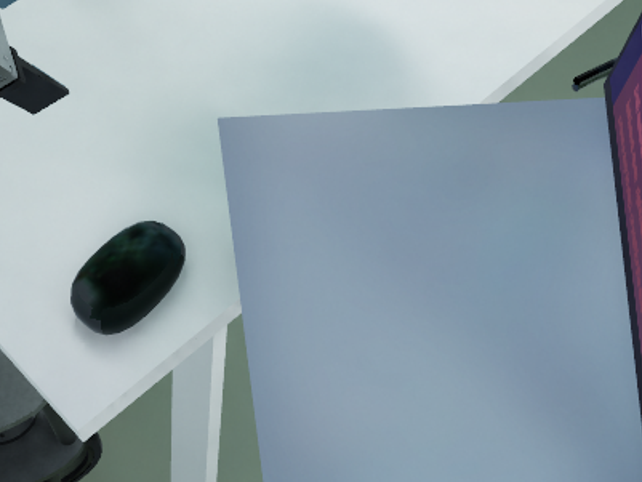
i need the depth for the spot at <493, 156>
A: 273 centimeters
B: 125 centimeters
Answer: B
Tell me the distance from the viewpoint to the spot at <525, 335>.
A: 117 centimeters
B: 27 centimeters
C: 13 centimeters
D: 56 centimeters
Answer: A
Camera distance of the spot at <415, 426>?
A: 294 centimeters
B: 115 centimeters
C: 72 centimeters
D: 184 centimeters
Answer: B
